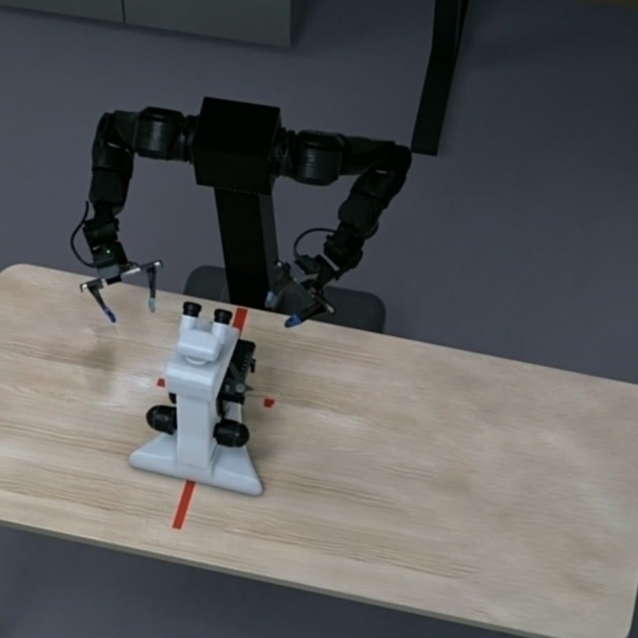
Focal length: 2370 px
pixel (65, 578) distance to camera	5.35 m
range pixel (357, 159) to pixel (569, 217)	1.51 m
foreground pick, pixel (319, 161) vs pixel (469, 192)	Pixel (319, 161)
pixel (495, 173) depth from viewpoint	6.05 m
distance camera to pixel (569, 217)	5.97 m
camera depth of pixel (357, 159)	4.57 m
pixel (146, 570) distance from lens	5.37 m
